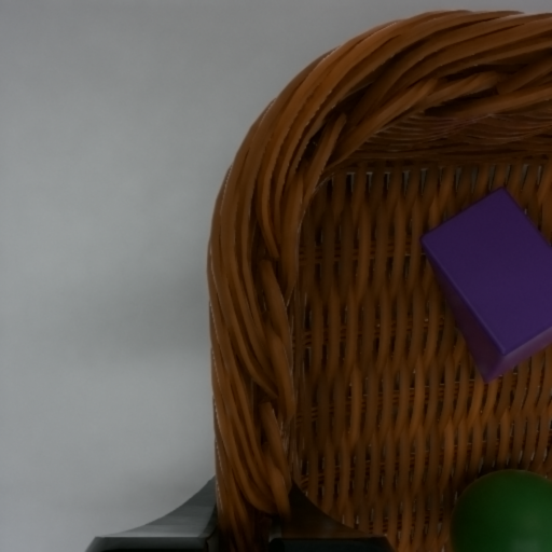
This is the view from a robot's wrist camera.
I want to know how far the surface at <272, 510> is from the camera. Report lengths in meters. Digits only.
0.126
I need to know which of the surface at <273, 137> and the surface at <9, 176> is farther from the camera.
surface at <9, 176>
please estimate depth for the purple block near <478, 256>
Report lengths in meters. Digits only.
0.164
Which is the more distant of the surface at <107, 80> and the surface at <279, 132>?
surface at <107, 80>
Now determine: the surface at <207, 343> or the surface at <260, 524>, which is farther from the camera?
surface at <207, 343>
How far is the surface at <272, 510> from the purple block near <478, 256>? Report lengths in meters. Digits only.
0.088
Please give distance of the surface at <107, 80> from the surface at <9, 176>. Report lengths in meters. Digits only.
0.038
